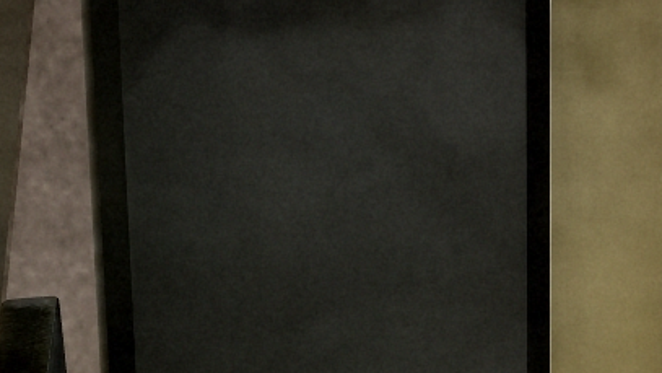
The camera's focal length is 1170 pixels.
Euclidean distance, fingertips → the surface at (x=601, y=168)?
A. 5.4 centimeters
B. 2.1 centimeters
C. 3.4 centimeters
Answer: A
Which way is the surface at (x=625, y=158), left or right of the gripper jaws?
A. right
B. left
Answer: A
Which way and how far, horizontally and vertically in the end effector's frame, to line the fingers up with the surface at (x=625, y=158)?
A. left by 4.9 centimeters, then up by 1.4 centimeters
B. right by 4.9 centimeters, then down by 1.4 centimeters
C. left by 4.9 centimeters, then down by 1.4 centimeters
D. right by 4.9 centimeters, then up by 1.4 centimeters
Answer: D
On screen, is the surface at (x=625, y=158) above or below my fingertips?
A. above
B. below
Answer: A
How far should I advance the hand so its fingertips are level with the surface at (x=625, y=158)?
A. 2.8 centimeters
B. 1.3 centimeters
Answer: A
